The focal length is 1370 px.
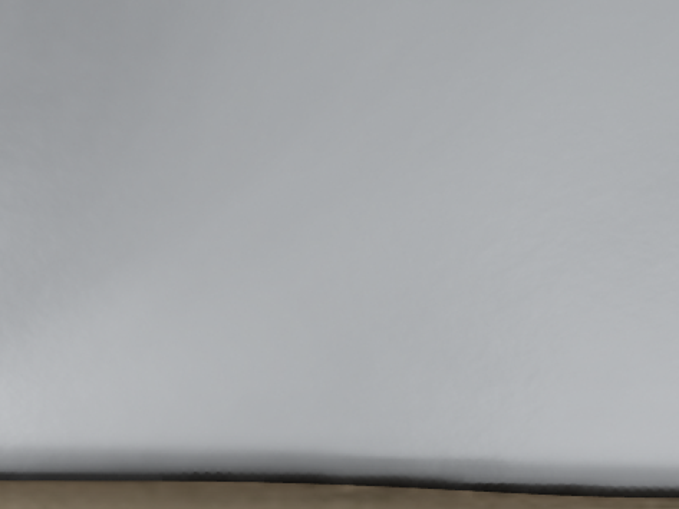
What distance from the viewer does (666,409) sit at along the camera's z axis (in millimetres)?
196

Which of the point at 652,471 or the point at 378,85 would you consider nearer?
the point at 378,85

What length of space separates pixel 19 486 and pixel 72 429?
1.2cm

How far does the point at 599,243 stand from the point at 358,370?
39 millimetres

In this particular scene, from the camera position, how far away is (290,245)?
0.604 ft

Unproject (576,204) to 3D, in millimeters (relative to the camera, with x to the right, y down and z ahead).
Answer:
(30, -6, 178)

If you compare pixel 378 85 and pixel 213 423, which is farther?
pixel 213 423

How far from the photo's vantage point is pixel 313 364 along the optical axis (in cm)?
19.5

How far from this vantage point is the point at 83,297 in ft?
0.63

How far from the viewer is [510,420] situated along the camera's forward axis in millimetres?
199

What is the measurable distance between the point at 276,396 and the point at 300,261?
0.96 inches

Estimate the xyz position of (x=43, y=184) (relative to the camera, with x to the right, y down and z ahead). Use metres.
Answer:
(-0.039, -0.009, 0.181)

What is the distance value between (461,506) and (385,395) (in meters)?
0.02

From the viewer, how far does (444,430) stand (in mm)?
201

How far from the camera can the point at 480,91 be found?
170mm

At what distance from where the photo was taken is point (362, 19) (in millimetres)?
165

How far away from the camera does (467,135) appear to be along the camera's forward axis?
6.82 inches

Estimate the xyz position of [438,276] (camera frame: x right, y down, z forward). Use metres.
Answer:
(0.013, 0.003, 0.186)

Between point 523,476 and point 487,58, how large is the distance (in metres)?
0.07

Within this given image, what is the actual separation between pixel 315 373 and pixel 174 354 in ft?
0.07
